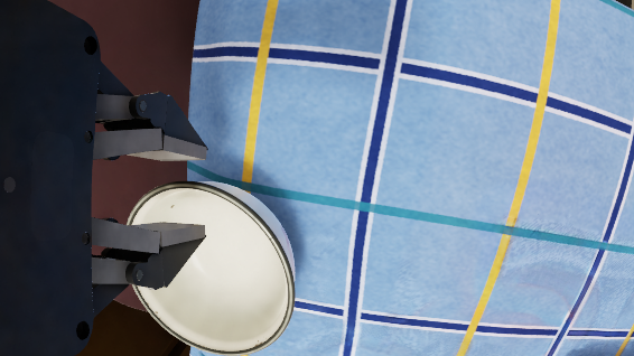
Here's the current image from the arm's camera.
The lateral move that lines the hand up with the spot at (x=290, y=110) is 46 mm right.
To line the gripper up with the spot at (x=268, y=170), it needs to move 31 mm right.
In the plane perpendicular to the gripper's axis, the tool must move to align with the spot at (x=253, y=349) by 25 mm right and 90 mm down.
For the arm to point straight at the spot at (x=290, y=110), its up/down shift in the gripper's own frame is 46 mm up.
The end-effector-frame vertical offset from the gripper line to the spot at (x=268, y=170) comes out to 13 mm up.
